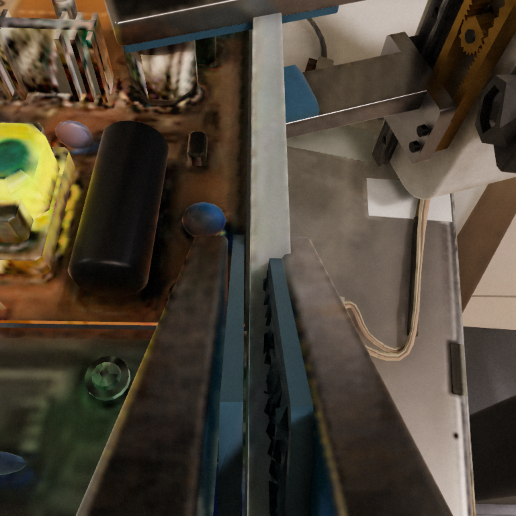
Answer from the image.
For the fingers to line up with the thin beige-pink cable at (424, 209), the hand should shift 8 centimetres to the right.
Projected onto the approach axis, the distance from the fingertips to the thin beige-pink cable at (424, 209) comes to 13 centimetres.
